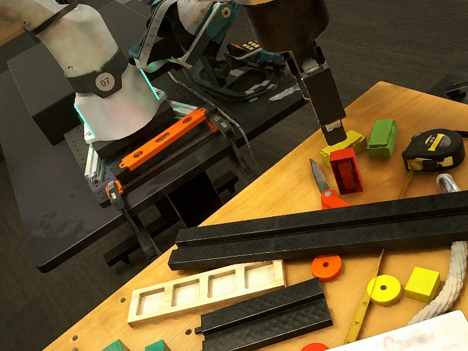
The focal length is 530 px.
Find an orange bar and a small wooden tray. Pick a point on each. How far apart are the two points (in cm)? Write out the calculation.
Orange bar: pixel (177, 131), depth ≈ 97.5 cm
Small wooden tray: pixel (230, 288), depth ≈ 67.5 cm
Gap across the image ≈ 24.8 cm
Depth gap = 97.5 - 67.5 = 30.0 cm
Straight-line distance = sqrt(gap across the image^2 + depth gap^2) = sqrt(24.8^2 + 30.0^2) = 38.9 cm
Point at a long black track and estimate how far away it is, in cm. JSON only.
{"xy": [359, 222], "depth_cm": 65.0}
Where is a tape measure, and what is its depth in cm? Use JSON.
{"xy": [440, 152], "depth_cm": 67.6}
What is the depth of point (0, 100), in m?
1.603
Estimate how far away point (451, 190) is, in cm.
64.6
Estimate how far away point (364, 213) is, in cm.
65.0
